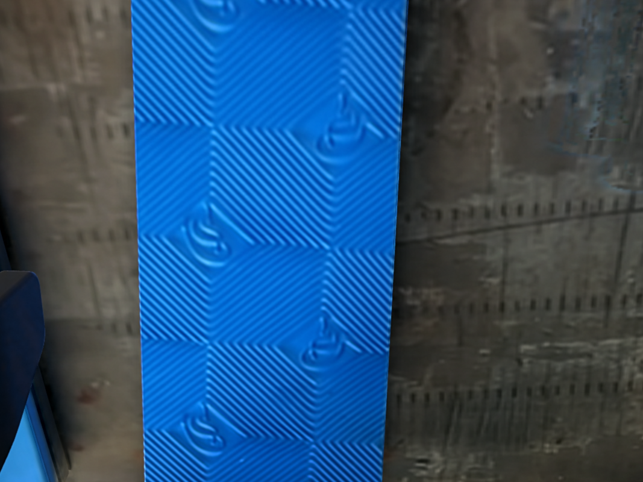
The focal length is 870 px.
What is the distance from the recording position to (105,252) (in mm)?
278

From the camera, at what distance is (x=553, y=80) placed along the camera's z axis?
0.25 metres

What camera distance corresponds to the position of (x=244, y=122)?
0.768ft

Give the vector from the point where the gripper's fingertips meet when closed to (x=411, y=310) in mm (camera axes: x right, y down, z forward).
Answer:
(23, 13, 174)

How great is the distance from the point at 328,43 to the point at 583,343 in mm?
139

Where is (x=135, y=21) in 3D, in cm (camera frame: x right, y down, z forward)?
(-4.8, -5.7, 22.3)

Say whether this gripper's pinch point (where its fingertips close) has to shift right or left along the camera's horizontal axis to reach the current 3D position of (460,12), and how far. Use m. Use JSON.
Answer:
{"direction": "right", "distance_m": 0.032}

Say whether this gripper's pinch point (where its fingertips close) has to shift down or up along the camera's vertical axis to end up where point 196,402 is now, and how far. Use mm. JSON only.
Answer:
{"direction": "down", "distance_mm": 41}

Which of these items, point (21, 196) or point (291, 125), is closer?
point (291, 125)

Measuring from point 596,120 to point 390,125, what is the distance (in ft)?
0.22

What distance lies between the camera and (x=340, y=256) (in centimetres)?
25.1

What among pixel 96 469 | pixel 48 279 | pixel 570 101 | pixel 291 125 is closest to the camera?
pixel 291 125

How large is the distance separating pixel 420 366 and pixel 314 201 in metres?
0.08

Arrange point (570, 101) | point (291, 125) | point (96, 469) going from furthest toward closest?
point (96, 469) > point (570, 101) > point (291, 125)

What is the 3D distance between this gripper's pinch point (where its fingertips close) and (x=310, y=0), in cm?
13.0

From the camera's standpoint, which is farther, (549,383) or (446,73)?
(549,383)

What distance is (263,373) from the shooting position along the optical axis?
0.27m

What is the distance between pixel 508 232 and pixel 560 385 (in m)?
0.06

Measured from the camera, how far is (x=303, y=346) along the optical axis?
264 mm

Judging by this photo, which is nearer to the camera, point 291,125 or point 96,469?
point 291,125

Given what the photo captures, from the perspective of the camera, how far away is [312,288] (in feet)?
0.84

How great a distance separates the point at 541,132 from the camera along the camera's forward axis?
10.26 inches

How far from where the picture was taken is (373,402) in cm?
27.3

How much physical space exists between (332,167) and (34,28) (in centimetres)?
9.5

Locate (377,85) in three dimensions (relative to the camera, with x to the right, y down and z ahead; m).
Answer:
(0.015, -0.041, 0.230)

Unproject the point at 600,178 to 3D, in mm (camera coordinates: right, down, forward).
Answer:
(86, -19, 267)

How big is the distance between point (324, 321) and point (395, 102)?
2.76 inches
